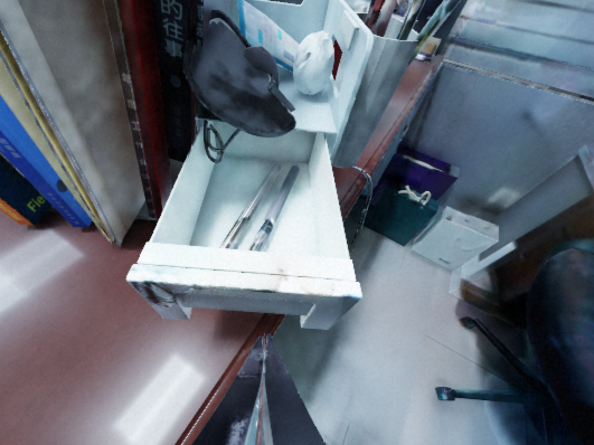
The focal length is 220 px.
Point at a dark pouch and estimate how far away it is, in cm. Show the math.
Position in the image: (229, 65)
Endpoints: (208, 27), (252, 135)
Size in pixels = √((252 - 208)² + (135 - 27)²) = 117 px
Physical size ≈ 9.0 cm
Distance from the camera = focal length × physical size / size in pixels = 220 × 9.0 / 117 = 16.9 cm
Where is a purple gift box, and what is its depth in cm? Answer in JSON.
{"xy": [420, 178], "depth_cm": 114.2}
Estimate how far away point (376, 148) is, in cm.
43.2
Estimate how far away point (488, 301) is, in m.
1.063
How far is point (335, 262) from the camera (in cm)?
11.8
